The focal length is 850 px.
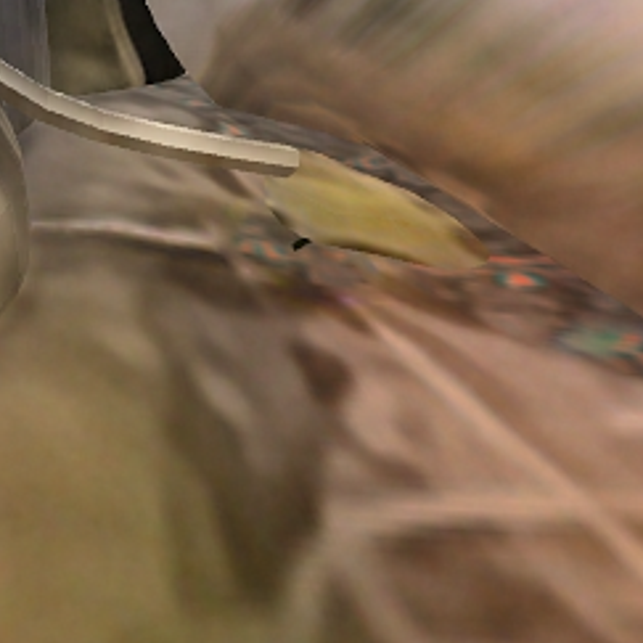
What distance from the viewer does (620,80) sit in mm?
142

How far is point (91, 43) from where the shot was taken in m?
0.296

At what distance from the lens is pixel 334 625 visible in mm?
106

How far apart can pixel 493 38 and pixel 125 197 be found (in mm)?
96

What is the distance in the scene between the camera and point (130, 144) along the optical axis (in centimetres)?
14.5

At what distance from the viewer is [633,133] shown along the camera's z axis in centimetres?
14.2

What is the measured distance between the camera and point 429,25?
17.8 centimetres

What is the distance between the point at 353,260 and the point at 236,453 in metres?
0.094

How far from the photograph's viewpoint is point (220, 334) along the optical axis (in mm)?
164

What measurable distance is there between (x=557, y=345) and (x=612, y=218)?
3.7 cm

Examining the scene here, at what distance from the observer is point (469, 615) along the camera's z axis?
0.370 feet

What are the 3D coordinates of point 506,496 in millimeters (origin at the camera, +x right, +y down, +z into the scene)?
(29, 28, 136)

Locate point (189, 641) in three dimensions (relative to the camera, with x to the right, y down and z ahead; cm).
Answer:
(-1.5, 3.7, 9.5)

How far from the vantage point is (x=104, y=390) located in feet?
0.427

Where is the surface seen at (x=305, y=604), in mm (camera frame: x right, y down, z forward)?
(-2, 37, 108)

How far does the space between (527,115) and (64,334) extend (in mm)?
93
